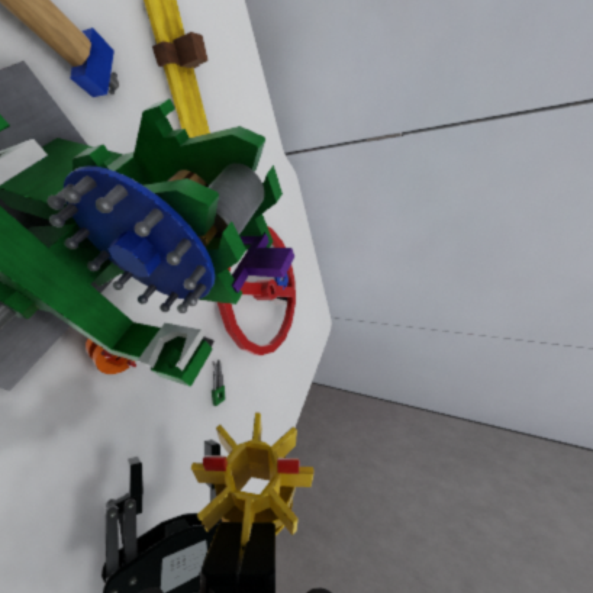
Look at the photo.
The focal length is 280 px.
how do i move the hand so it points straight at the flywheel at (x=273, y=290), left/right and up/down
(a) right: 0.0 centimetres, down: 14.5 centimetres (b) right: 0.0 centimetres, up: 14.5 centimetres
(b)
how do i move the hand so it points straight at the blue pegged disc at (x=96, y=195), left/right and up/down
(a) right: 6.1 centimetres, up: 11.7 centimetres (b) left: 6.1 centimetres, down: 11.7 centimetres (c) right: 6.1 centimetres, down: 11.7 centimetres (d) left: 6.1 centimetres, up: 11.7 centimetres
(d)
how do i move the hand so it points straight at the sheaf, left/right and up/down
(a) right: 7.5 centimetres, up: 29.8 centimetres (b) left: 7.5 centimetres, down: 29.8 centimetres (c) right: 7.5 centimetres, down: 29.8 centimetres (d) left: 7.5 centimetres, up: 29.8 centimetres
(d)
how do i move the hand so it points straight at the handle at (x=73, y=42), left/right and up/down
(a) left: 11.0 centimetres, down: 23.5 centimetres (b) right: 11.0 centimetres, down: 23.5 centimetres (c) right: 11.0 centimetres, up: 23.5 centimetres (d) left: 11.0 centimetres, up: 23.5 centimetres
(d)
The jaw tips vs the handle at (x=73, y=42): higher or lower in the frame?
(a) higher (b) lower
(b)
